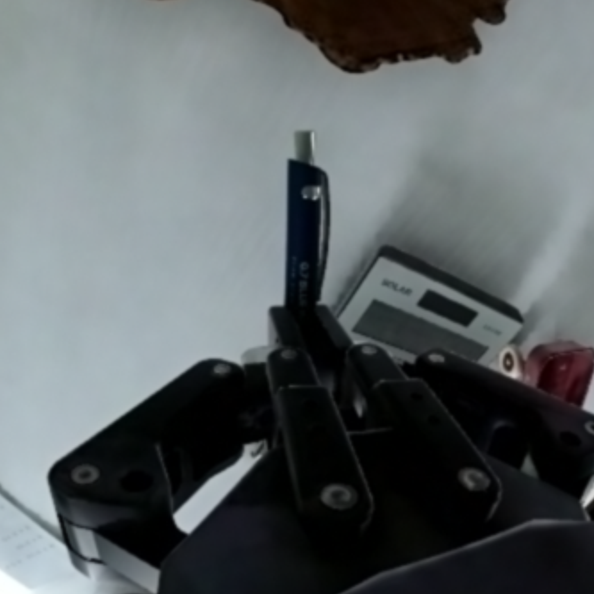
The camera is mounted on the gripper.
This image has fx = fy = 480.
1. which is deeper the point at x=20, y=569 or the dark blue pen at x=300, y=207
point at x=20, y=569
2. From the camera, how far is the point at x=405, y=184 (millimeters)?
239
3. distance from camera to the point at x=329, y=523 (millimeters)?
68
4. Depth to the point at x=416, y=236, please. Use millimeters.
251
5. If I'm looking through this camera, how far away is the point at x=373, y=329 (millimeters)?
243
